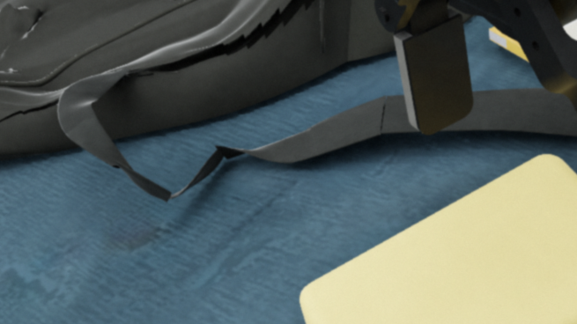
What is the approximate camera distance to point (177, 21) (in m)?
0.489

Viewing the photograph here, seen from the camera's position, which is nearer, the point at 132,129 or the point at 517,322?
the point at 517,322

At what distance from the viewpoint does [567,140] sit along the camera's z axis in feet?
1.268

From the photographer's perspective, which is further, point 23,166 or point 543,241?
point 23,166

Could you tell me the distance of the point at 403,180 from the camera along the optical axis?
0.390m

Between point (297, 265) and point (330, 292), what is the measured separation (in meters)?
0.055

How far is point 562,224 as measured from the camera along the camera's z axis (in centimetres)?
30.9

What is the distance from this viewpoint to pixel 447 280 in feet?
0.986

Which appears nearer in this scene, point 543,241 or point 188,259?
point 543,241

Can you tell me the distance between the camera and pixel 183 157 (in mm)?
439

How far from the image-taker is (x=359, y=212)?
1.244ft

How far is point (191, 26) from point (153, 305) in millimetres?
171

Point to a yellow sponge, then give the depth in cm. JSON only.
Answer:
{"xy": [499, 290], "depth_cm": 29.2}

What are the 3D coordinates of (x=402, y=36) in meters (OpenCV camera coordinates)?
(0.036, -0.039, 0.307)

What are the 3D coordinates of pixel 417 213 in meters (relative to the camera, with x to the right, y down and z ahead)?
(0.049, 0.020, 0.371)

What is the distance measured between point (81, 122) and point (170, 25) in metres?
0.103

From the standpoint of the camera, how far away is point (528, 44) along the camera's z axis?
23.0cm

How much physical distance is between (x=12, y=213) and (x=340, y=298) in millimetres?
188
